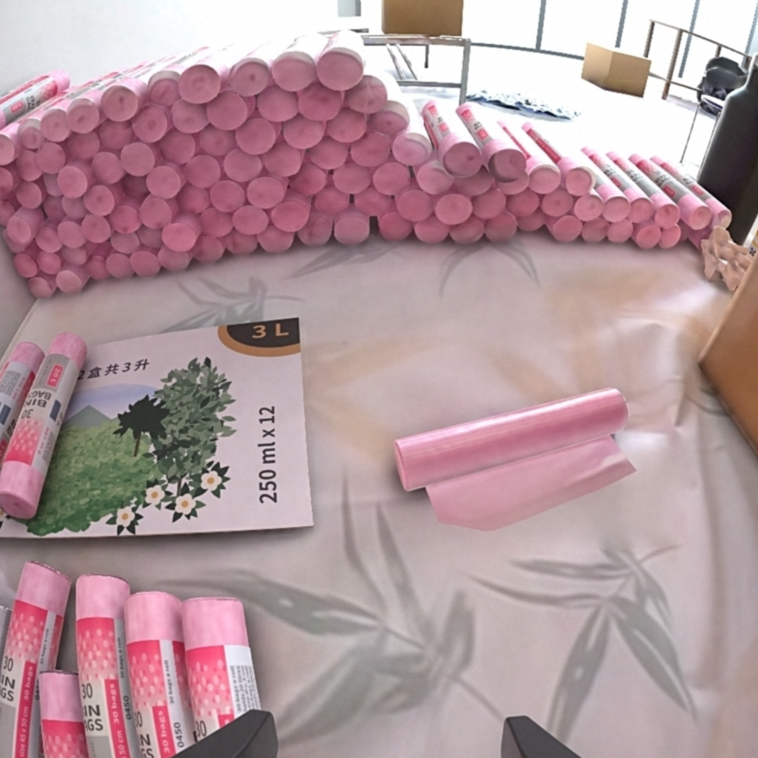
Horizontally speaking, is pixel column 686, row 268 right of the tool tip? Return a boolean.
True

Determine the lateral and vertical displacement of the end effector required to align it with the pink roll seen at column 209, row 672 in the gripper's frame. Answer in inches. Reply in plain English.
To line the gripper up with the pink roll seen at column 209, row 672 in its own frame, it should move 2.8 inches left and 1.4 inches down.

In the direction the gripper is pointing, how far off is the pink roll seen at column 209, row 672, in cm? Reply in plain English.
The forward offset of the pink roll seen at column 209, row 672 from the gripper's fingertips along the gripper's axis is 6.7 centimeters.

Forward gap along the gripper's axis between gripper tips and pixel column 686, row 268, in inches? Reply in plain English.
The fingertips would draw even with pixel column 686, row 268 after a forward move of 11.2 inches.

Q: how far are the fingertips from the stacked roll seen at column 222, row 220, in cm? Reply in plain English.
Distance from the claw tips to the stacked roll seen at column 222, row 220 is estimated at 34.1 centimeters.

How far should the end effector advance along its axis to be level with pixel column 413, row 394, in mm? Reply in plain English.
In the pointing direction, the distance still to close between the jaws and pixel column 413, row 394 is 182 millimeters.

